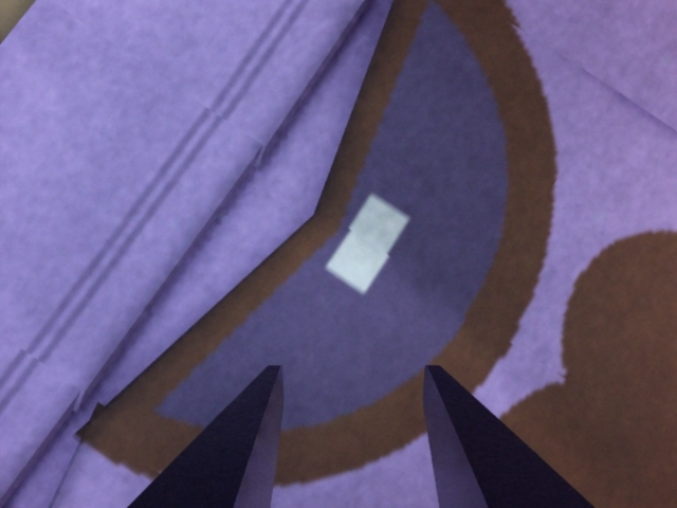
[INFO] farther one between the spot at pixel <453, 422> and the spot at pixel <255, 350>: the spot at pixel <255, 350>
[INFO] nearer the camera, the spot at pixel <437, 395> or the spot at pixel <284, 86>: the spot at pixel <437, 395>
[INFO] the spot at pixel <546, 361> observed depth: 21.2cm
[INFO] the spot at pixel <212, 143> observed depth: 21.1cm
